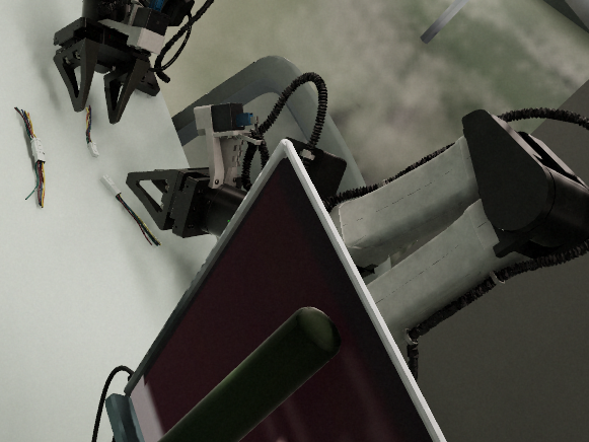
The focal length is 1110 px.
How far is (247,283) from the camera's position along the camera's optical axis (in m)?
0.65

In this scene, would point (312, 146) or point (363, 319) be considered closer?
point (363, 319)

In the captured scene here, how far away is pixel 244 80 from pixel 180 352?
2.710 feet

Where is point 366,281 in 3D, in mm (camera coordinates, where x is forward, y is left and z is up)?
(1229, -79, -66)

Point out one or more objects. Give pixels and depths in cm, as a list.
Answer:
- multicolour socket cable (108, 181): 125.5 cm

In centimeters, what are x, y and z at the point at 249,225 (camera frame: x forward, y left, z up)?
(65.4, 2.6, -0.3)

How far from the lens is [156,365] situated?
28.74 inches

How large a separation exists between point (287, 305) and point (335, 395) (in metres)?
0.07

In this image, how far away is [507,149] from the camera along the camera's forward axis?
938 millimetres

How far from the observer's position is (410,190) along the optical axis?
103.1cm

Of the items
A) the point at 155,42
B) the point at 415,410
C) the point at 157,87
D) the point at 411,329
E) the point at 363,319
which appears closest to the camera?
the point at 415,410

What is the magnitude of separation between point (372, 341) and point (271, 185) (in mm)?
129

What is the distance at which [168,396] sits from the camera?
2.337 feet

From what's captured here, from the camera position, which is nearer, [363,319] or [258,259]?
[363,319]

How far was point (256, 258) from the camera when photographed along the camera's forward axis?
2.116 feet

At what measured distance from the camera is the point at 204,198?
1180 mm

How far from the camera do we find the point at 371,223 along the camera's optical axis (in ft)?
3.45

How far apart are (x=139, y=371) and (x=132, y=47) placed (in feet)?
1.96
